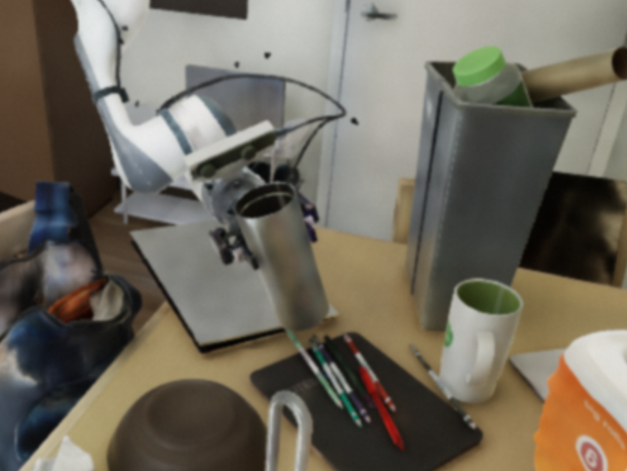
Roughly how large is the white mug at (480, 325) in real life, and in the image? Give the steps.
True size ≈ 16.4 cm
Edge pixels: (462, 401), (492, 281)
Size in the image = √((492 − 462)² + (401 − 281)²) = 124 px
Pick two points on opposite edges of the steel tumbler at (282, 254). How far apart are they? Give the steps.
True size ≈ 20.2 cm
Edge pixels: (259, 185), (307, 329)
Size in the image = √((307 − 259)² + (329 − 185)²) = 152 px
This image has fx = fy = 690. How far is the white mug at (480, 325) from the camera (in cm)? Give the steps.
Depth = focal length × true size ÷ size in the image = 690 × 16.4 ÷ 124 = 91.3 cm
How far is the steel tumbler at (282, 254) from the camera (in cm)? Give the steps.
Depth = focal length × true size ÷ size in the image = 690 × 20.2 ÷ 152 = 91.7 cm
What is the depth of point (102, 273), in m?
1.098
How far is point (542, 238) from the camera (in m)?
1.335
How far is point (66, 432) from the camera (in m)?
0.851
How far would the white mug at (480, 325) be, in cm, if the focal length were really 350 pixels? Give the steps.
Depth = focal length × true size ÷ size in the image = 350 × 16.4 ÷ 124 = 46.3 cm
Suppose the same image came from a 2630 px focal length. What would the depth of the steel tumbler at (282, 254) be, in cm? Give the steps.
Depth = focal length × true size ÷ size in the image = 2630 × 20.2 ÷ 152 = 349.5 cm
